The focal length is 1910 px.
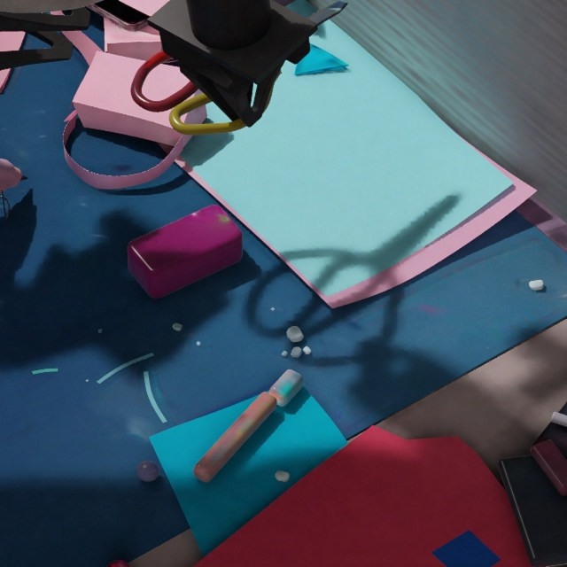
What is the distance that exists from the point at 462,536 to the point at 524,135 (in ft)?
1.269

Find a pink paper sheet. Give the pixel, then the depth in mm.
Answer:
[508,205], 1557 mm

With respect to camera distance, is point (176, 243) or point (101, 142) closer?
point (176, 243)

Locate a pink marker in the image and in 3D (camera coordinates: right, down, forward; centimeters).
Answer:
(225, 444), at (-4.2, 11.5, 136.7)

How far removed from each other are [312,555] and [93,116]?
0.484 metres

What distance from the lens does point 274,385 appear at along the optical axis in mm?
1410

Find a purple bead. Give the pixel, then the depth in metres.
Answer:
[144,470], 1.353 metres

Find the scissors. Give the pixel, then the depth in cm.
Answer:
(181, 106), 140.9 cm

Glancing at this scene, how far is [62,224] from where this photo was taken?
155.0 cm

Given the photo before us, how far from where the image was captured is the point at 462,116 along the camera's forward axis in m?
1.626

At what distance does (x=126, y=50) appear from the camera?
1.672m

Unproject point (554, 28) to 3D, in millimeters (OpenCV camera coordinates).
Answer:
(209, -197, 1473)

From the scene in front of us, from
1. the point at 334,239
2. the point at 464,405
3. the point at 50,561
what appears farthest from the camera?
the point at 334,239

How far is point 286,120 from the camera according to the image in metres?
1.643

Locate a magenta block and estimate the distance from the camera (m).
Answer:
(179, 267), 1.480 m

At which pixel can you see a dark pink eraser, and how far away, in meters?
[557, 464], 1.355 meters

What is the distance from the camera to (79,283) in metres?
1.502

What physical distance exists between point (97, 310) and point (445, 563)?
35.3 centimetres

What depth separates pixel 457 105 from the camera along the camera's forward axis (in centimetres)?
162.7

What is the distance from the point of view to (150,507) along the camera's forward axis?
134.7 cm

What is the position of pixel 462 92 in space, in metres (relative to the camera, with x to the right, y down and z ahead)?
(0.152, -0.161, 1.612)

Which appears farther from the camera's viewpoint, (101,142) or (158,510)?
(101,142)

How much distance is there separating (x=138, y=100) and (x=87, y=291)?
17.0cm
